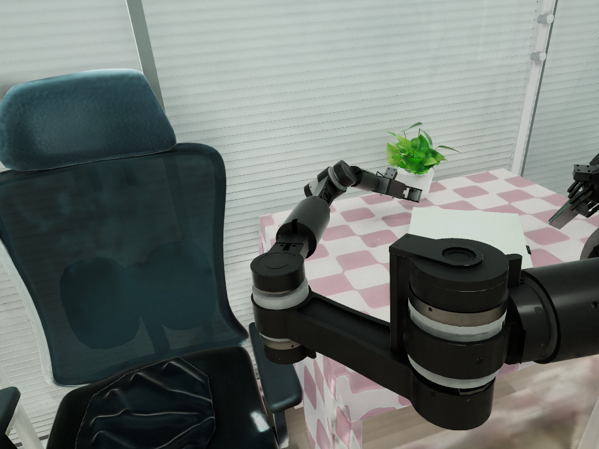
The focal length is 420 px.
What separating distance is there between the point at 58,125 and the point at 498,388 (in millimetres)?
1613

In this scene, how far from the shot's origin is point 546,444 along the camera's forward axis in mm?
1331

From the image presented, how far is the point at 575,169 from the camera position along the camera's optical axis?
76.3 centimetres

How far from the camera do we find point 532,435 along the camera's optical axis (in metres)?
1.362

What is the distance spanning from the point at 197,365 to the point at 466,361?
2.947 ft

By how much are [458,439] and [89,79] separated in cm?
148.4

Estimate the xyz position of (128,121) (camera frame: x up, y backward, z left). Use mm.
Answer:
(219, -883, 361)

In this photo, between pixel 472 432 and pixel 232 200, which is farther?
pixel 472 432

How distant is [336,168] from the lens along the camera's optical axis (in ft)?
2.840

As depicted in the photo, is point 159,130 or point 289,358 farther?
point 159,130

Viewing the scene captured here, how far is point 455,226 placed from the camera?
94.8 centimetres

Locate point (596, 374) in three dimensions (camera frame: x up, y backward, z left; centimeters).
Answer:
(-55.7, -154.8, -110.4)

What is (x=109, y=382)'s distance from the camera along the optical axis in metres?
1.104

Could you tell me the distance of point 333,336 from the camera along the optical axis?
502 millimetres

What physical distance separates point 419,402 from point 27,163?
0.881 m

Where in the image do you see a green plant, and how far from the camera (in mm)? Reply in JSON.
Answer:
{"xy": [423, 172], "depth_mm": 1134}

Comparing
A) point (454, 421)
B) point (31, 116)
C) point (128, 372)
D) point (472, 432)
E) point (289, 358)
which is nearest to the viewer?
point (454, 421)

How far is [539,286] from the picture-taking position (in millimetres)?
401
